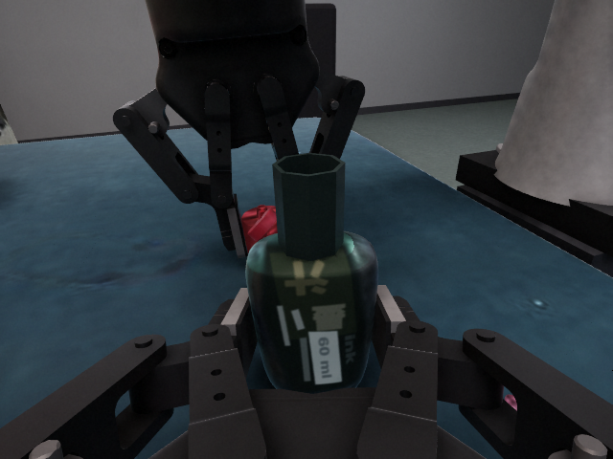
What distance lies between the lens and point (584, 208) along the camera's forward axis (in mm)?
259

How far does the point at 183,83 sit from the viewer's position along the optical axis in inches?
7.02

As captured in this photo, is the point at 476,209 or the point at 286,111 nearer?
the point at 286,111

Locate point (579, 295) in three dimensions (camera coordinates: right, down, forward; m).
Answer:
(0.159, 0.039, 0.210)

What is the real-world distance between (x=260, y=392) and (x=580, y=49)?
304 mm

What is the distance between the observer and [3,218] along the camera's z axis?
0.322 meters

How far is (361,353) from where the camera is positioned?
14.1 cm

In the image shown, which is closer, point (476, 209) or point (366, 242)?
point (366, 242)

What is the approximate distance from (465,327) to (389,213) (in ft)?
0.451

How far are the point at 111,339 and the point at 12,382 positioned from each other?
42mm

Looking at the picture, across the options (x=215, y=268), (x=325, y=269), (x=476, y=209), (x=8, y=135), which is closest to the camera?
(x=325, y=269)

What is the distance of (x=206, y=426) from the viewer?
63 millimetres

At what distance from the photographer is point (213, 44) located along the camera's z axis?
17.2cm

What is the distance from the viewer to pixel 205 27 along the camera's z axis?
14.9cm

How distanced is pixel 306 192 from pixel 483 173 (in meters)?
0.291

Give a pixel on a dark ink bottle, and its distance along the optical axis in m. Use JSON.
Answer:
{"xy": [317, 296], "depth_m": 0.123}

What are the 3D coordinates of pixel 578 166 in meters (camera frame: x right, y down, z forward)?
(0.198, -0.046, 0.263)

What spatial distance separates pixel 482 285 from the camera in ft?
0.724
